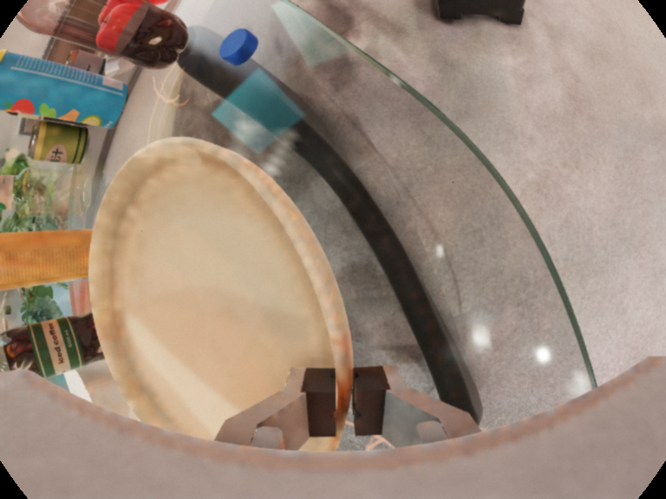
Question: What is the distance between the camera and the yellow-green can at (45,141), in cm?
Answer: 22.3 cm

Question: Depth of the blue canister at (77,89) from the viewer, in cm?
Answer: 17.3 cm

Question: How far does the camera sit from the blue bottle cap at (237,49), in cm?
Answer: 14.9 cm

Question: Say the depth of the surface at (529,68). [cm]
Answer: 37.1 cm

